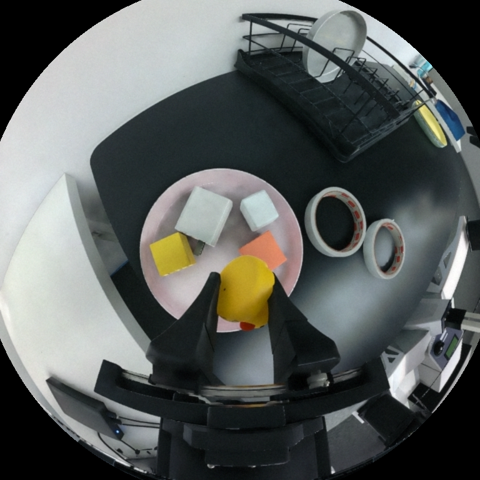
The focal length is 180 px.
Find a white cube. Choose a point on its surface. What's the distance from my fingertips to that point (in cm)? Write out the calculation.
Where the fingertips would meet: at (241, 282), depth ≈ 12.5 cm
White cube: at (256, 215), depth ≈ 17.5 cm
Forward = object depth - fingertip depth = 17.5 - 12.5 = 5.0 cm
Right of the fingertips ≈ 1.6 cm
Down from the fingertips ≈ -5.5 cm
Straight-line distance = sqrt(forward^2 + right^2 + down^2) = sqrt(5.0^2 + 1.6^2 + (-5.5)^2) = 7.6 cm
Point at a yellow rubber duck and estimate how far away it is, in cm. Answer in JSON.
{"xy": [241, 289], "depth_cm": 10.4}
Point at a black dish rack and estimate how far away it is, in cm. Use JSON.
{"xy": [390, 111], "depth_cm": 10.9}
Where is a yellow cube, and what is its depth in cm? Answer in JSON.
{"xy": [171, 254], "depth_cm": 16.6}
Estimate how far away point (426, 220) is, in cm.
23.7
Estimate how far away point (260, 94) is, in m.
0.23
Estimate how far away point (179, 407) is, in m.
0.04
